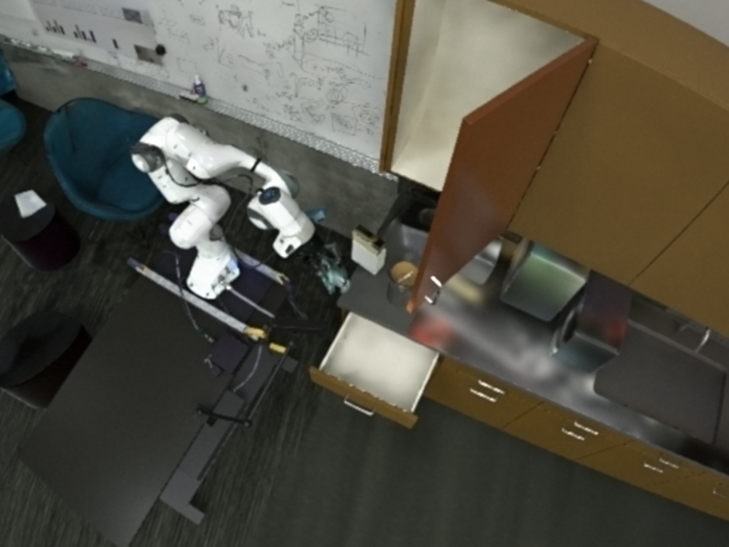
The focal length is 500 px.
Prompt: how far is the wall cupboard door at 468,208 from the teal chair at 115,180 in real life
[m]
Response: 2.50 m

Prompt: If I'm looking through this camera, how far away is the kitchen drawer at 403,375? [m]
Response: 2.06 m or so.

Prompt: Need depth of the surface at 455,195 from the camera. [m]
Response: Approximately 0.98 m.

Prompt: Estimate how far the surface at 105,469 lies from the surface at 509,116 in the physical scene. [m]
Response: Around 1.73 m, point to point.

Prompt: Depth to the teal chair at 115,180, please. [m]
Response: The camera is 2.82 m from the teal chair at 115,180.

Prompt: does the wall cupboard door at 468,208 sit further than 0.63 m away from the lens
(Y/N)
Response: Y

